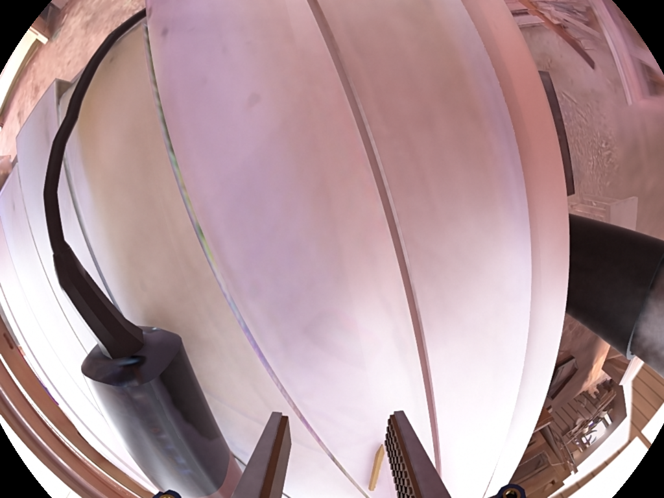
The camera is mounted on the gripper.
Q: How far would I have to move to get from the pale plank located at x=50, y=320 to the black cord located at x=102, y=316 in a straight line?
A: 154 mm
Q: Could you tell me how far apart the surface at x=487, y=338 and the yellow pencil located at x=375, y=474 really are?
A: 140 mm
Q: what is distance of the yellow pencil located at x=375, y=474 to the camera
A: 145 mm
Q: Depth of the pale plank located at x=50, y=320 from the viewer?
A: 114 mm
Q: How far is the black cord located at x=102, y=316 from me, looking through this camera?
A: 67 mm
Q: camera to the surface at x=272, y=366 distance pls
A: 116 mm
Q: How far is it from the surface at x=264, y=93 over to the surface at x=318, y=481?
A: 265 mm
